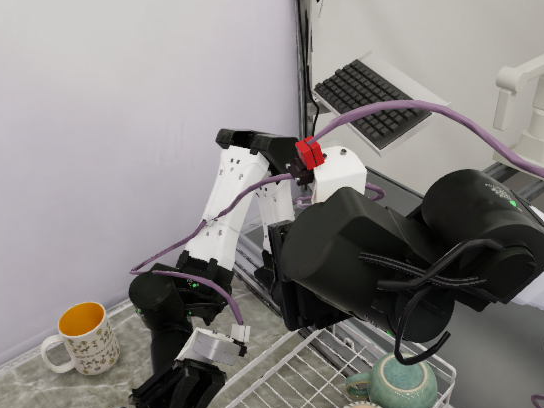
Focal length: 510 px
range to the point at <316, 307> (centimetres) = 44
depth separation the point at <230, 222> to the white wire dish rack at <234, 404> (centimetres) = 12
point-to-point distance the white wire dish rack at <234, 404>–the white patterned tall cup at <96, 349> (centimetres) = 29
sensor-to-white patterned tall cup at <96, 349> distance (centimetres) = 96
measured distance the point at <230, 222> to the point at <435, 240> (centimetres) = 41
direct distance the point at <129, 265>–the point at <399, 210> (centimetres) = 70
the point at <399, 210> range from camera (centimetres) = 136
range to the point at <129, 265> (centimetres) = 120
